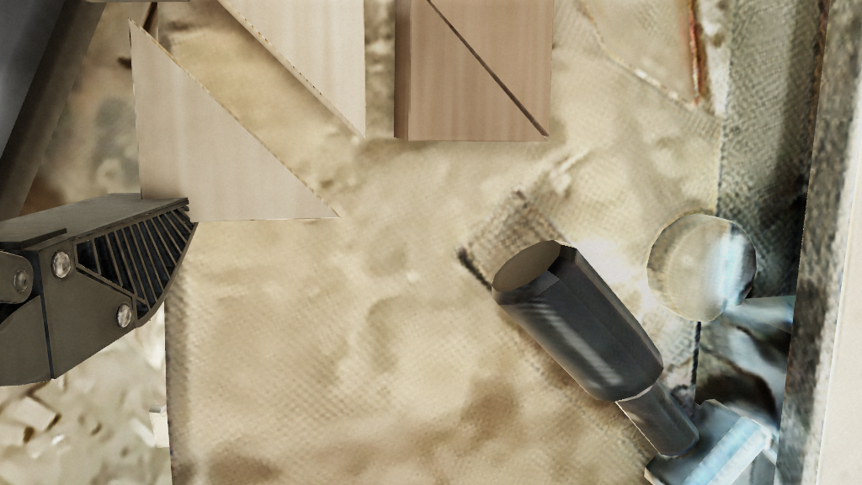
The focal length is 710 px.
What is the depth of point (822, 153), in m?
0.225
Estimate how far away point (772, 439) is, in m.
0.253
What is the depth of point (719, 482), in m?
0.250
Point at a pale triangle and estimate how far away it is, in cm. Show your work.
Pixel: (231, 183)
Edges: (157, 198), (235, 116)
Size in pixels = sqrt((235 - 157)^2 + (198 - 116)^2) = 113 px
Physical size ≈ 2.8 cm
Depth = focal length * physical size / size in pixels = 710 * 2.8 / 113 = 17.6 cm
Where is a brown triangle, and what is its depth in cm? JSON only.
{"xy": [428, 53], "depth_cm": 22.9}
